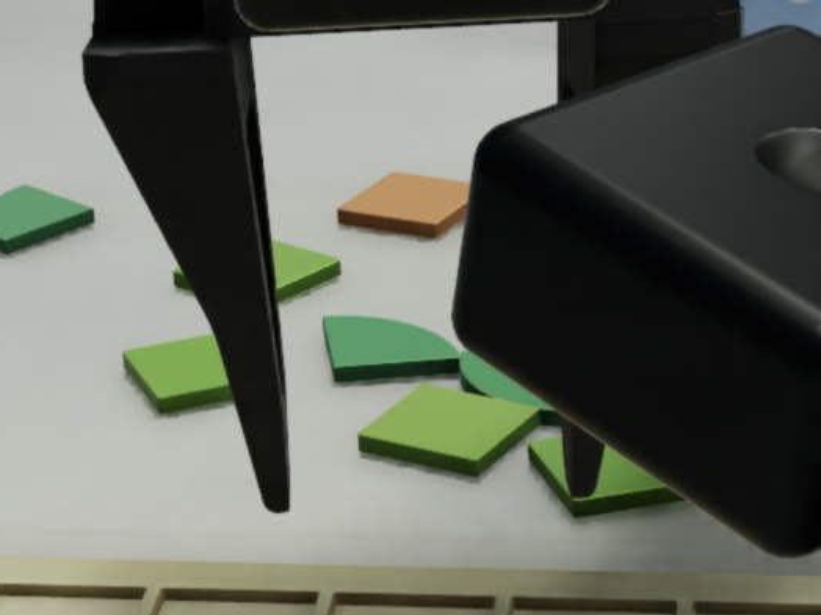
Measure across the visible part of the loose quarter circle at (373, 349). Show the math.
Actual size ≈ 2.6 cm
Edges: (327, 349), (457, 349)
Size in the image = 457 − 327 = 130 px
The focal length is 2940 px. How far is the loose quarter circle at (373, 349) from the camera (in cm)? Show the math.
Depth = focal length × actual size ÷ size in the image = 2940 × 2.6 ÷ 130 = 58.8 cm
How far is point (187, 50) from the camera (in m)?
0.390
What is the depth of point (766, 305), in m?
0.228
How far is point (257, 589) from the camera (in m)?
0.491
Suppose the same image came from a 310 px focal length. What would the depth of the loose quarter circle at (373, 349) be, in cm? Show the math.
Depth = focal length × actual size ÷ size in the image = 310 × 2.6 ÷ 130 = 6.2 cm
